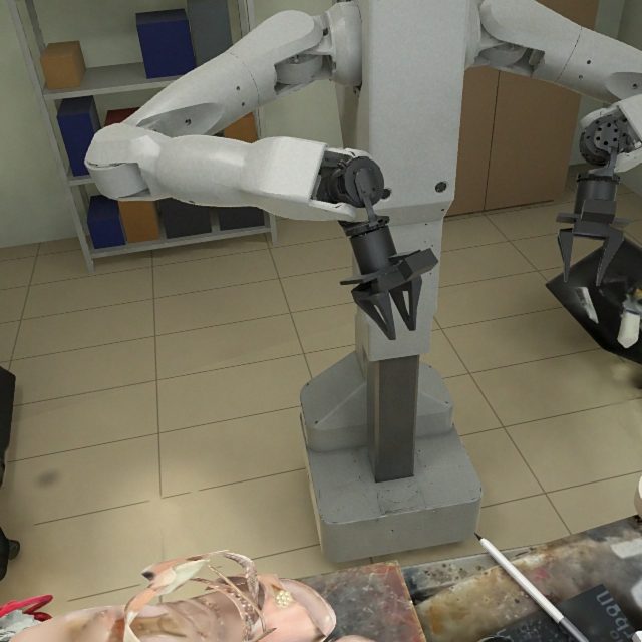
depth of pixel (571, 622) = 28.6 inches
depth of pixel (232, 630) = 25.5 inches
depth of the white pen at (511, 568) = 30.4 inches
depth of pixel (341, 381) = 82.7 inches
